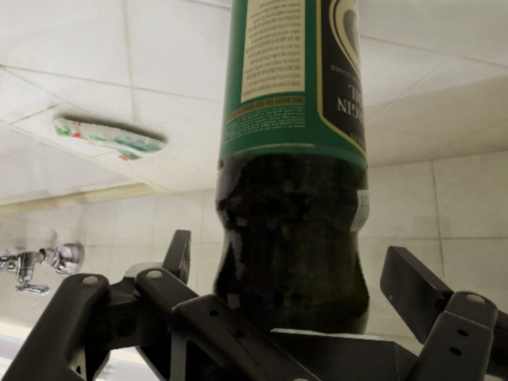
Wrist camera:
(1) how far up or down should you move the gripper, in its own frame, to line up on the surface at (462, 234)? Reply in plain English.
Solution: Move 3.2 in down.
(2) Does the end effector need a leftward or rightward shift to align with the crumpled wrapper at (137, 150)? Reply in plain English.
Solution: Looks like left.
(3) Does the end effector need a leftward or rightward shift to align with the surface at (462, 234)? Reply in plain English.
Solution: Looks like right.
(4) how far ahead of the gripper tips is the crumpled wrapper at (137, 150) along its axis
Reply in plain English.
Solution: Around 9.3 in to go.
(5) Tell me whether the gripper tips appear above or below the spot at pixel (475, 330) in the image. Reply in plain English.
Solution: In the image, the gripper tips are above the spot at pixel (475, 330).
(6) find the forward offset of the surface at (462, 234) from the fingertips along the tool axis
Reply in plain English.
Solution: It's 7.9 in.
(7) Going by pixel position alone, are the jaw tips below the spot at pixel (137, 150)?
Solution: Yes.
